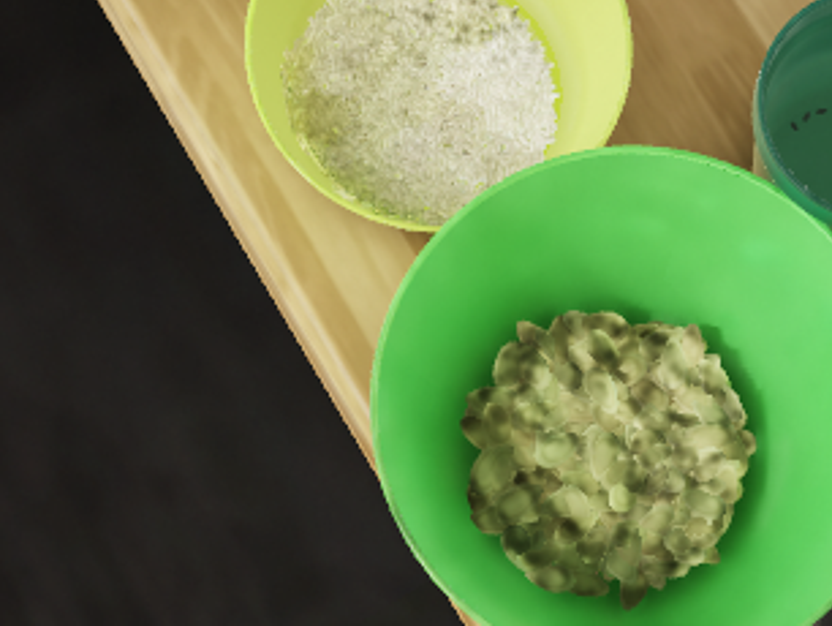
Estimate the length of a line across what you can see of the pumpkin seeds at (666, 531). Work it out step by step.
Actual size ≈ 2.9 cm
Edge pixels: (641, 484), (687, 571)
Size in pixels = √((687 - 641)² + (571 - 484)²) = 98 px
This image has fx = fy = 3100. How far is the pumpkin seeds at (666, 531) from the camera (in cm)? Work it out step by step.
Distance = focal length · actual size / size in pixels = 3100 · 2.9 / 98 = 91.7 cm
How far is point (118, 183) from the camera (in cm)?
176.8
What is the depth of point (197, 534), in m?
1.704
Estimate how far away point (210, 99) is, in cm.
99.4
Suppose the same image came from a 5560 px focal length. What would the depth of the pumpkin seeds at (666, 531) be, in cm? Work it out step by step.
Distance = focal length · actual size / size in pixels = 5560 · 2.9 / 98 = 164.5 cm
